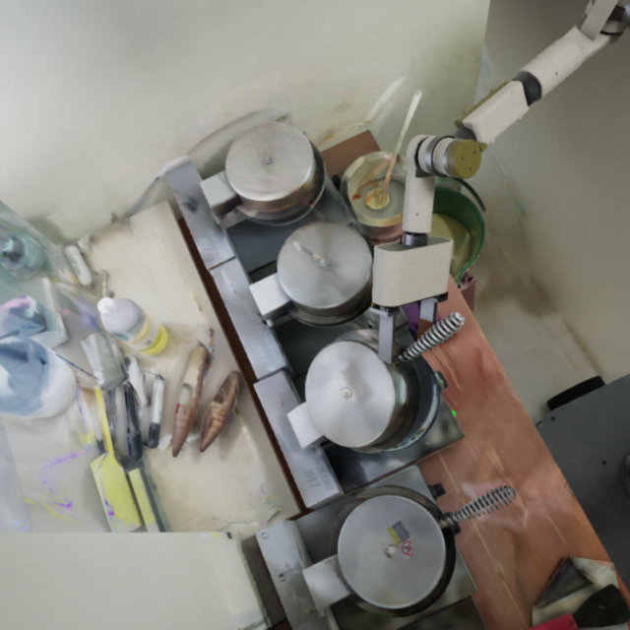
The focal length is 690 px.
1. Estimate how far from the lens the yellow utensil located at 119,508 is.
1.31 meters
2. How far into the scene is the silver-grey sheet located at 579,587, counting from the camera?
1.27 meters
3. From the silver-grey sheet located at 579,587, how far is the point at 293,366?
0.68 meters
4. Is the steel waffle iron located at 266,172 more distant from the camera than 2 meters? (yes/no)
no
5. Is the separation between the point at 183,412 and the camera under 0.61 meters? (yes/no)
no
6. What's the camera's distance to the point at 257,554?
1.38 meters
7. Give me the depth of the point at 353,329.
1.42 meters
